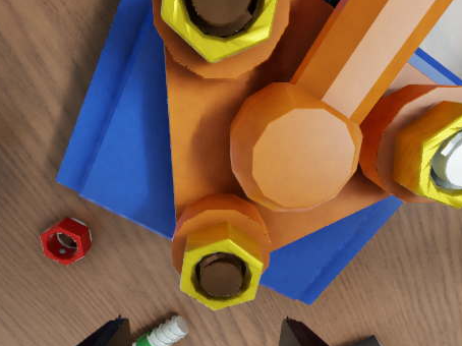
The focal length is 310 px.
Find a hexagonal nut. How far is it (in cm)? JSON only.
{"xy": [244, 246], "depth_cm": 11.5}
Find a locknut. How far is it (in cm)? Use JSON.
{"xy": [83, 240], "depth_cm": 23.1}
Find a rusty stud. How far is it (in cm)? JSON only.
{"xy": [210, 272], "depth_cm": 11.5}
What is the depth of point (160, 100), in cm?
14.7
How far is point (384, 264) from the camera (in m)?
0.254
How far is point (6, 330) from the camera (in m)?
0.291
